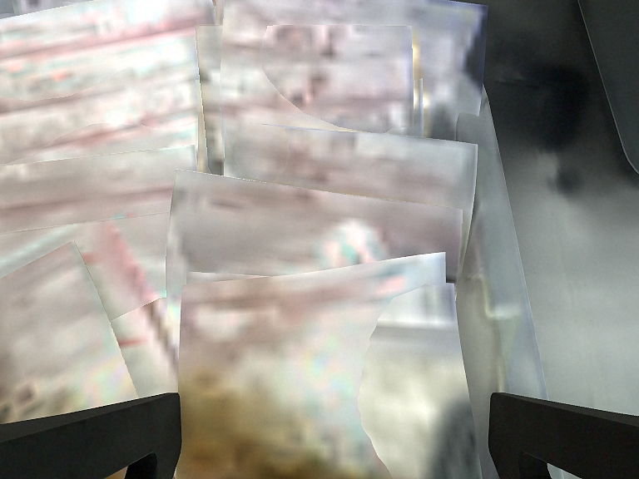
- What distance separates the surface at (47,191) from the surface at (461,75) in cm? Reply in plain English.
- The straight-line distance between the surface at (47,191) and the surface at (461,75) is 13.9 cm.
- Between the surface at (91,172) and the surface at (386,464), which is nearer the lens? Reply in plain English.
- In the comparison between the surface at (386,464) and the surface at (91,172), the closer to the camera is the surface at (386,464).
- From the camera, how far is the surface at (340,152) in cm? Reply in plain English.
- The camera sees the surface at (340,152) at a depth of 13.4 cm.
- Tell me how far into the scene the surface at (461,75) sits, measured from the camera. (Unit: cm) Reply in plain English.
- Looking through the camera, the surface at (461,75) is about 13.7 cm away.
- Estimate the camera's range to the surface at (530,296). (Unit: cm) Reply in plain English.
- The distance from the camera to the surface at (530,296) is 18.6 cm.
